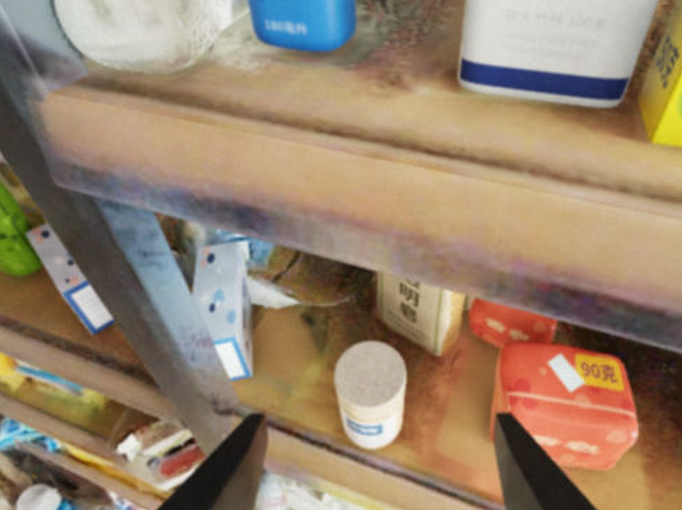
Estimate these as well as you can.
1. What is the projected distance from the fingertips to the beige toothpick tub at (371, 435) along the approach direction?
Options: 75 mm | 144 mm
144 mm
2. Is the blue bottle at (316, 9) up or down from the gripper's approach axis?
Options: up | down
up
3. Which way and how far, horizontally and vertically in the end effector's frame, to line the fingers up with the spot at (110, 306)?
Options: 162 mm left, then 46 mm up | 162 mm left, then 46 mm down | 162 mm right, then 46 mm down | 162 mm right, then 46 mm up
162 mm left, then 46 mm down
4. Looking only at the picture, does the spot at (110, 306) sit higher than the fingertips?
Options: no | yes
yes
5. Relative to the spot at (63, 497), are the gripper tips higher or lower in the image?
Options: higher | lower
higher
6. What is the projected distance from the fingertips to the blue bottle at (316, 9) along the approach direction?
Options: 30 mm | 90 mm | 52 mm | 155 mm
90 mm
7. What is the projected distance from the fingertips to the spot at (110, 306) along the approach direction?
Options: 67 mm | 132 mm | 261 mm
132 mm
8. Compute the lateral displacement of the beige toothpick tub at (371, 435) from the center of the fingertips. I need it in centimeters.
1.1 cm left.
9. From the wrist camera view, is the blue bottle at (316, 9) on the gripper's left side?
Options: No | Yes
Yes
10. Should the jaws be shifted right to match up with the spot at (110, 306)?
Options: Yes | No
No
